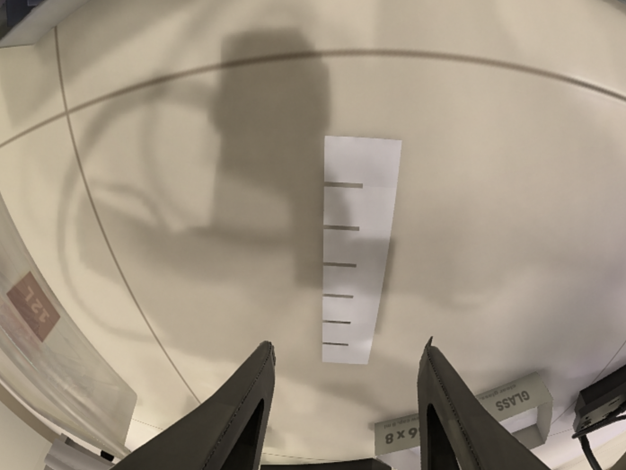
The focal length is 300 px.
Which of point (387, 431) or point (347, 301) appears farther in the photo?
point (387, 431)

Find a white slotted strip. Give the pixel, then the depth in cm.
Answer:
(342, 154), 11.2 cm

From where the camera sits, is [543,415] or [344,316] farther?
[543,415]

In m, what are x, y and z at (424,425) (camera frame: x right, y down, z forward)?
(0.035, 0.061, 0.078)

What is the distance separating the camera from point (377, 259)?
0.441 feet

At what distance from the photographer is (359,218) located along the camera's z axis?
4.92 inches

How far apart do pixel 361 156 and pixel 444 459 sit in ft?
0.364

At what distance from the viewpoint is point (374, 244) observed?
0.131m

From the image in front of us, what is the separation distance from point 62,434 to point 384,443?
97.6 centimetres

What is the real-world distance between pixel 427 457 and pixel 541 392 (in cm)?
16.8

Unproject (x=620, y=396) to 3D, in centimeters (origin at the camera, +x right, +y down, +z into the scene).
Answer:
(31.0, 16.5, 15.5)

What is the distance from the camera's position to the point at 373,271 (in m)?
0.138

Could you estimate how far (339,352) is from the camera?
0.173 metres

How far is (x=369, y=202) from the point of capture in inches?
4.75

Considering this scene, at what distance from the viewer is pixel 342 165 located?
114 mm

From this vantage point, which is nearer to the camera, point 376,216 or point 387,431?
point 376,216

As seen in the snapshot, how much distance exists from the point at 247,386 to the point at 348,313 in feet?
0.296

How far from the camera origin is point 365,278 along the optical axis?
14.1cm
